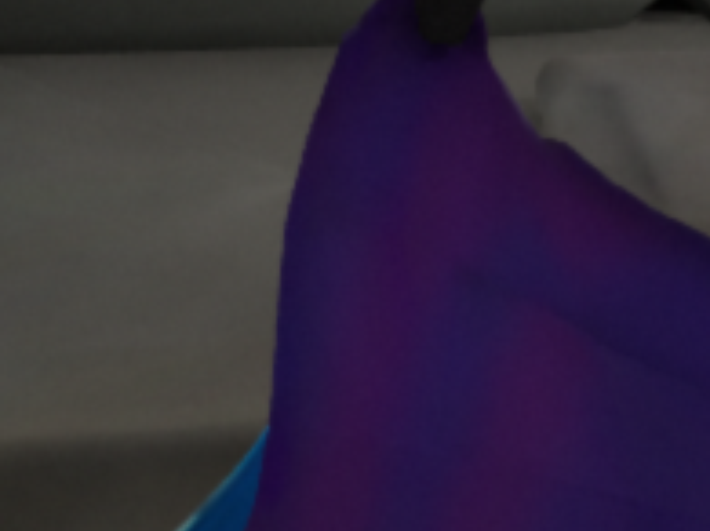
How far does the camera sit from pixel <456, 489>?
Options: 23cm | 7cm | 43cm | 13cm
43cm
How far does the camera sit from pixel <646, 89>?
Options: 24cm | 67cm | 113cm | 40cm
113cm
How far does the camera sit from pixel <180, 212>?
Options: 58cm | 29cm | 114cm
114cm
